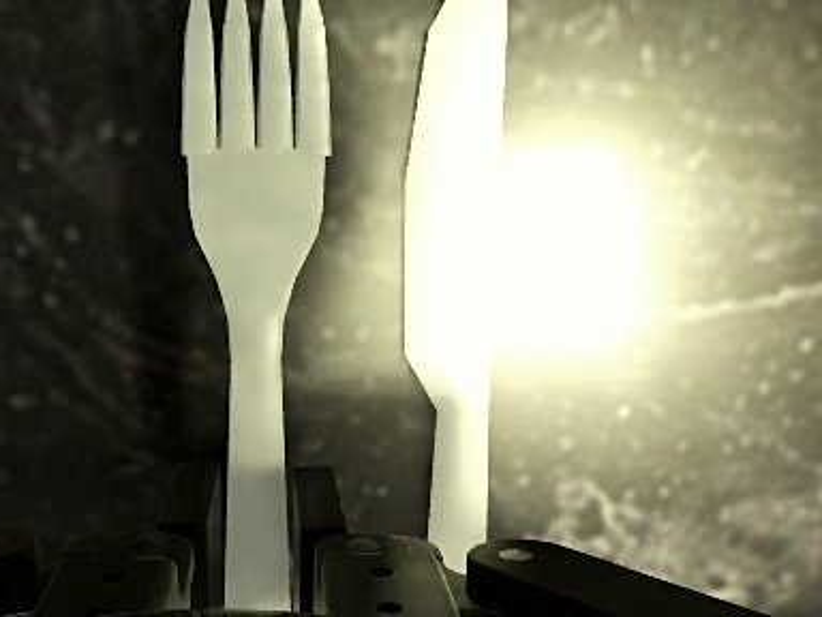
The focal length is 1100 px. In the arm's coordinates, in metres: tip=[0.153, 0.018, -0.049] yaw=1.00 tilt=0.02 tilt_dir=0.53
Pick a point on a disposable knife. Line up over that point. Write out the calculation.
Disposable knife: pixel (467, 129)
Spot straight below the gripper: (257, 494)
Gap right in the picture: about 0.036 m
Gap up in the picture: about 0.065 m
Picture right, in the arm's axes = (cos(yaw), sin(yaw)) = (cos(1.00), sin(1.00)) = (0.540, 0.841)
Picture up, in the arm's axes = (-sin(yaw), cos(yaw)) = (-0.841, 0.540)
Move = gap right * picture right + gap up * picture up = 0.036 * (0.540, 0.841) + 0.065 * (-0.841, 0.540) = (-0.035, 0.065) m
Goal = tip + move = (0.153, 0.018) + (-0.035, 0.065) = (0.118, 0.083) m
Distance to move = sqrt((-0.035)^2 + 0.065^2) = 0.074 m
Already lined up (within 0.02 m)? 0.074 >= 0.02, so no
